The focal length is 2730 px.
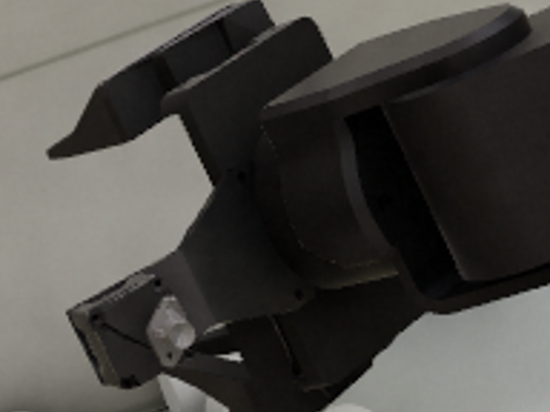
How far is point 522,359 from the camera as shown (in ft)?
4.172

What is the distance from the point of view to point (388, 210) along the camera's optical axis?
796 mm

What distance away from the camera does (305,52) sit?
0.853 meters

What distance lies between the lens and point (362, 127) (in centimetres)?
79.2

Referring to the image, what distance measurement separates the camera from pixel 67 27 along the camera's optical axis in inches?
47.00

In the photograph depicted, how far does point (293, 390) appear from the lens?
84.5 centimetres

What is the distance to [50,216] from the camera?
4.036 ft

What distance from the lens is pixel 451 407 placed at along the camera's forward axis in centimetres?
124.9

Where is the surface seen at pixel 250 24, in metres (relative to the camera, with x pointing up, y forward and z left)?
(0.058, 0.863, 0.008)

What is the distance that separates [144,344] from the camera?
774mm
